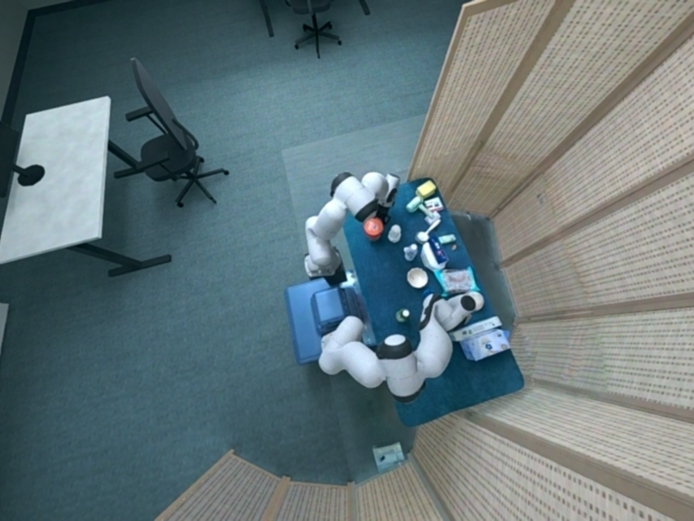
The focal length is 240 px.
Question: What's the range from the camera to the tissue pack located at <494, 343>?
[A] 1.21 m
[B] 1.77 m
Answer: A

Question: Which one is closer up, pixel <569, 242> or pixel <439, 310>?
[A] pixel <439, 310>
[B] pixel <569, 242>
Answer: A

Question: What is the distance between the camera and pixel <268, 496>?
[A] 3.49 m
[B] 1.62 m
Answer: B

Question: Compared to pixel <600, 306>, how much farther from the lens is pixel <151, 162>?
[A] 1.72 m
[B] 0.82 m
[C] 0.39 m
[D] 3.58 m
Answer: B

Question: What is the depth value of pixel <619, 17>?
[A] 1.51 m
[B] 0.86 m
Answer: B

